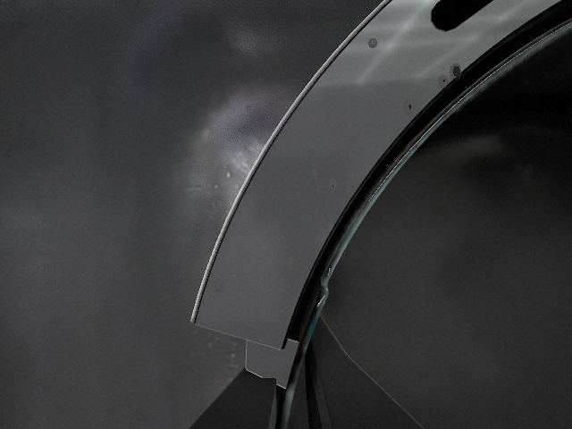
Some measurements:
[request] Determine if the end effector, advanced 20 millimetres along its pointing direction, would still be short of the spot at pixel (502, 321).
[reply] yep
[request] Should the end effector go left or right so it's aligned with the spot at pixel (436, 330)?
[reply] right
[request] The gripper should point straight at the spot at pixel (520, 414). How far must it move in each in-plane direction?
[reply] 120 millimetres right, then 87 millimetres down
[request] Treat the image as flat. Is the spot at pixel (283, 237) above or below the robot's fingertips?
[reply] above
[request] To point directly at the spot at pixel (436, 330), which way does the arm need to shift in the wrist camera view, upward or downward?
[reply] down
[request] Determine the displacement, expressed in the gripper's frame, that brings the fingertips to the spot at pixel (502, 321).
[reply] 108 millimetres right, then 41 millimetres down, then 44 millimetres forward
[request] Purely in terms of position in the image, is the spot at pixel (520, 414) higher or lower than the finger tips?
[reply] lower
